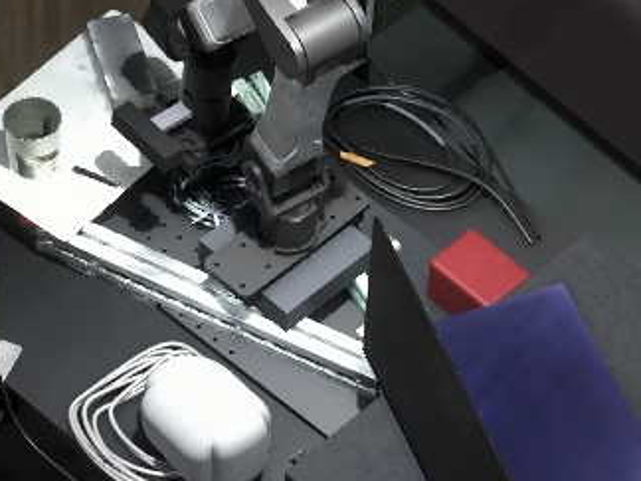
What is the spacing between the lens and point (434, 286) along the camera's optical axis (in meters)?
4.310

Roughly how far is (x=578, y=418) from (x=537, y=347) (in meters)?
0.101

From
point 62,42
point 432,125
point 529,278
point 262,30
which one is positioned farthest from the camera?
point 432,125

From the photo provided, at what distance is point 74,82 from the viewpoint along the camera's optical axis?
445.4 cm

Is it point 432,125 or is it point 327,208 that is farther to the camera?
point 432,125

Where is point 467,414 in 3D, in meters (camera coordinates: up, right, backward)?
(-0.174, 0.147, -3.841)

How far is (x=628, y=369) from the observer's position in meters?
4.156

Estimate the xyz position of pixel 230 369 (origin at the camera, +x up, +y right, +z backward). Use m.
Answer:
(-0.143, -0.100, -4.281)

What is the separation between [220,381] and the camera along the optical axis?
414.4 cm

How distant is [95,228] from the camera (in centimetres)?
432.6

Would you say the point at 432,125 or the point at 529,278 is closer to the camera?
the point at 529,278

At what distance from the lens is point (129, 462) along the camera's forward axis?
4200mm

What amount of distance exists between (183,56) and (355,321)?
37.3 cm

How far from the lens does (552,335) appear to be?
4160 mm

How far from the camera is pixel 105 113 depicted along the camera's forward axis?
442.3 centimetres

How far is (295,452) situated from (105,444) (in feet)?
0.683

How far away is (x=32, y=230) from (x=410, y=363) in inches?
23.33
